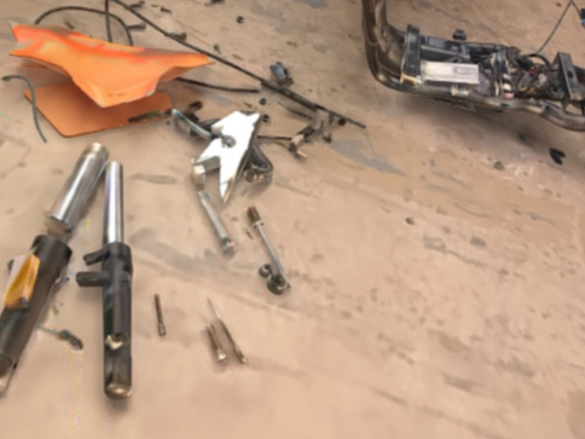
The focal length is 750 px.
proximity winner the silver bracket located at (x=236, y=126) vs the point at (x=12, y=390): point at (x=12, y=390)
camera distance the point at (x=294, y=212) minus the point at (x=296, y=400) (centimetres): 19.8
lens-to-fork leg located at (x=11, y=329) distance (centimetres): 88.0
